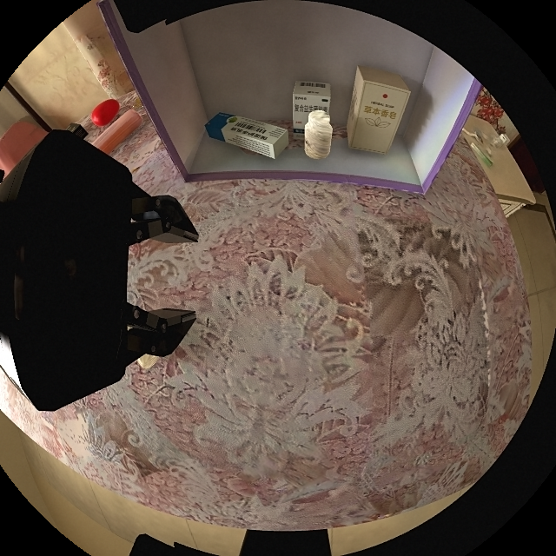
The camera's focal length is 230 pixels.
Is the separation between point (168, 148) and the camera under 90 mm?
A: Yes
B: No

B: No

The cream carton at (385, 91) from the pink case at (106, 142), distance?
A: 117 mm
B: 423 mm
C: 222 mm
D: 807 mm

B: 423 mm

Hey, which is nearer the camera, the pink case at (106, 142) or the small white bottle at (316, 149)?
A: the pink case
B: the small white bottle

B: the small white bottle

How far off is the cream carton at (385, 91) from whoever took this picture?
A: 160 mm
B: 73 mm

A: 160 mm

